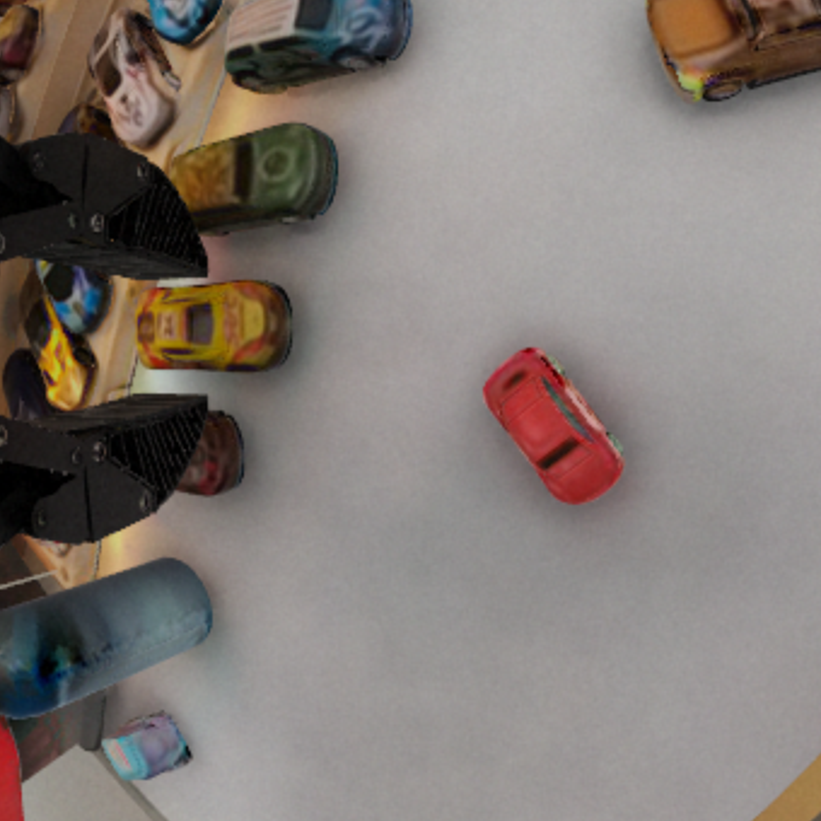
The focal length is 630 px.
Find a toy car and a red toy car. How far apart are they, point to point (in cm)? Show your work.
Toy car: at (261, 47), depth ≈ 17.3 cm
Red toy car: at (530, 394), depth ≈ 14.8 cm
Difference across the image ≈ 12.9 cm
Depth difference = 17.3 − 14.8 = 2.5 cm
Distance = √(difference across the image² + depth difference²) = √(12.9² + 2.5²) = 13.1 cm
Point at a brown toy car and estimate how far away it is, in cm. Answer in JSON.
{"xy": [706, 13], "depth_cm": 12.0}
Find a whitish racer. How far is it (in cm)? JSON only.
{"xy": [134, 78], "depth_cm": 19.6}
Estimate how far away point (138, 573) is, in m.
0.216
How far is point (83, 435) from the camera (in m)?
0.123
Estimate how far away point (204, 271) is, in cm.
18.4
